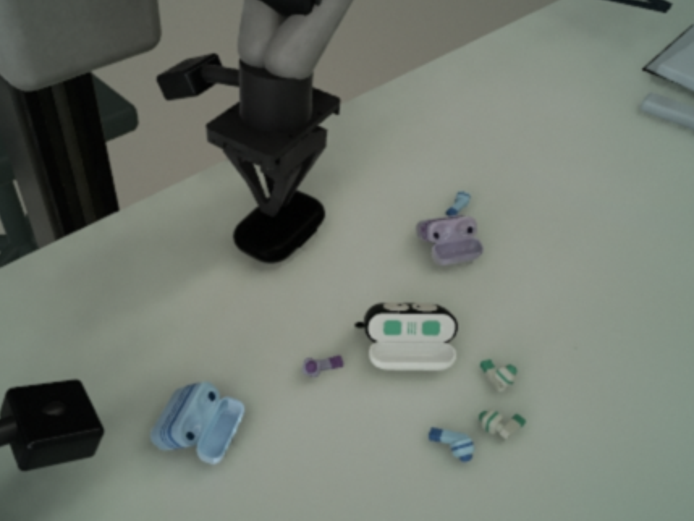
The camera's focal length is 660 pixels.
farther one between the lavender earbud case at <447, 235> and the small white earbud at <512, 426> - The lavender earbud case.
the light blue earbud case at <217, 424> distance from viewpoint - 46.8 centimetres.
depth at the spot at <96, 212> - 92.6 centimetres.
the black earbud case at <408, 324> observed depth - 51.7 centimetres.
camera depth of the spot at <387, 342> - 51.9 centimetres.
